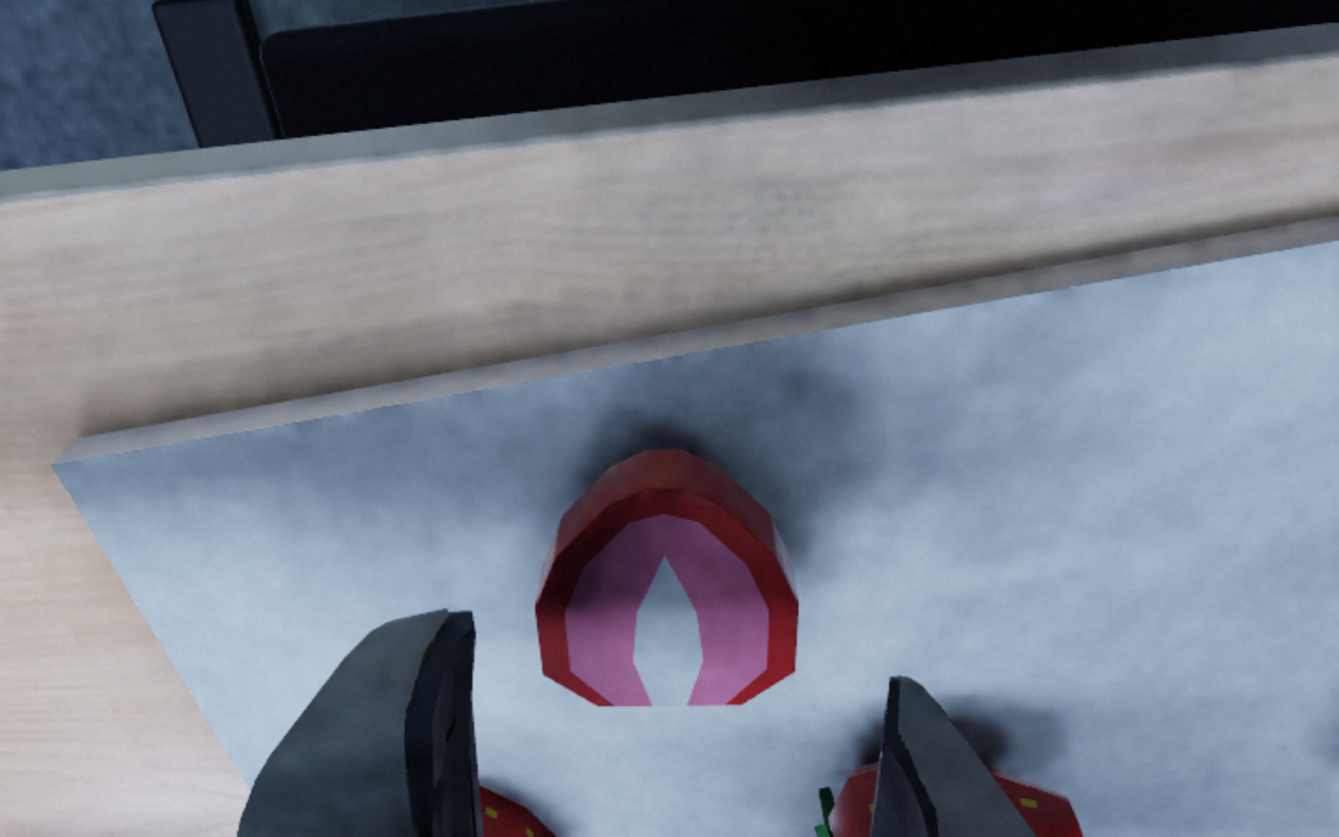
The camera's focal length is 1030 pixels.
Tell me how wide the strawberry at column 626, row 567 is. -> 3.8 centimetres.
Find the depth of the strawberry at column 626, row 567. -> 15.2 centimetres.
